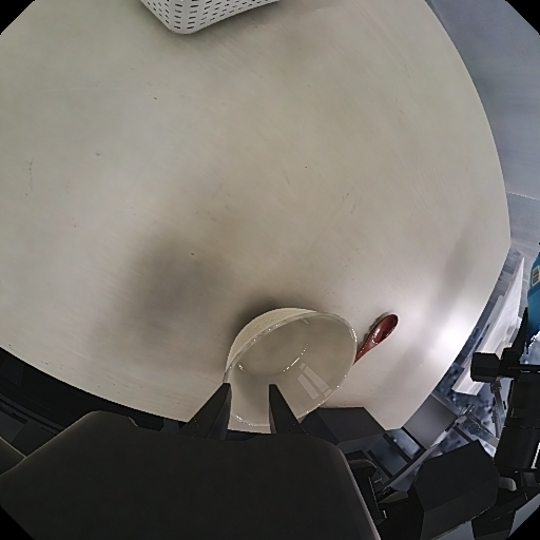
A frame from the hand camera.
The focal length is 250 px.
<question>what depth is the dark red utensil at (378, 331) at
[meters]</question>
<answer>0.305 meters.</answer>
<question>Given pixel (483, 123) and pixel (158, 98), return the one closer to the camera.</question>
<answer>Pixel (158, 98).</answer>
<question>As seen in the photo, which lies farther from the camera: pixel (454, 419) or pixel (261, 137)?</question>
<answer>Pixel (454, 419).</answer>
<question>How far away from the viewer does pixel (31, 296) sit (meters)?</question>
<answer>0.135 meters.</answer>
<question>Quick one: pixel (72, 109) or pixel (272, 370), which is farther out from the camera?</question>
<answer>Pixel (272, 370).</answer>
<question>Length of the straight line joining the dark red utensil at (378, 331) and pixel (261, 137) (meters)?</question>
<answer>0.275 meters.</answer>
